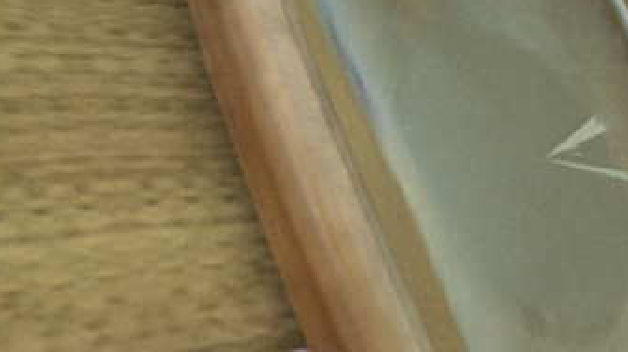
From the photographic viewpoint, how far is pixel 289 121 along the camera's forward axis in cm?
48.2

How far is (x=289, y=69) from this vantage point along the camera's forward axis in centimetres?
48.6

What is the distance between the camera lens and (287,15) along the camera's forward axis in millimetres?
495

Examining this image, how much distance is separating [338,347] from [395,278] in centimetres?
3.3

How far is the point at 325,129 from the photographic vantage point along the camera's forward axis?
1.574ft

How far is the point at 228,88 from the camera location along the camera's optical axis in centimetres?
51.4

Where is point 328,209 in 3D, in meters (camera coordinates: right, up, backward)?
(0.005, -0.012, -0.471)

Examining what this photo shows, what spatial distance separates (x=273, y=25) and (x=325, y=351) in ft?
0.395

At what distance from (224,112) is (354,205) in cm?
7.9

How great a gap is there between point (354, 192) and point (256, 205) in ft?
0.174

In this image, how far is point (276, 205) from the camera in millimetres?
494

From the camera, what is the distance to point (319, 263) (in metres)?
0.475

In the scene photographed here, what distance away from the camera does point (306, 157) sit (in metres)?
0.477

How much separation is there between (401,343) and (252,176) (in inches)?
3.67

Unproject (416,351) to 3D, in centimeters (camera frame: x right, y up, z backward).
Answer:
(3.5, -6.0, -45.8)

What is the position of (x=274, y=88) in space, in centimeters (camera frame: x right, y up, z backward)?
(-1.4, 3.2, -48.6)

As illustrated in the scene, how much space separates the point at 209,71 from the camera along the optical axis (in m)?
0.528
